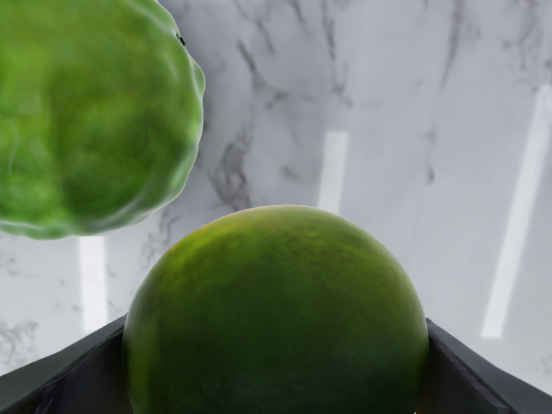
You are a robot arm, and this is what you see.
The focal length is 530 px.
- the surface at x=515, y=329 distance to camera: 0.22 meters
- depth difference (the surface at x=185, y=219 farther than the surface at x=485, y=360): 0.08 meters
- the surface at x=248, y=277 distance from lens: 0.11 meters
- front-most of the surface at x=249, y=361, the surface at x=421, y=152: The surface at x=249, y=361
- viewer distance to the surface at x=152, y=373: 0.11 meters
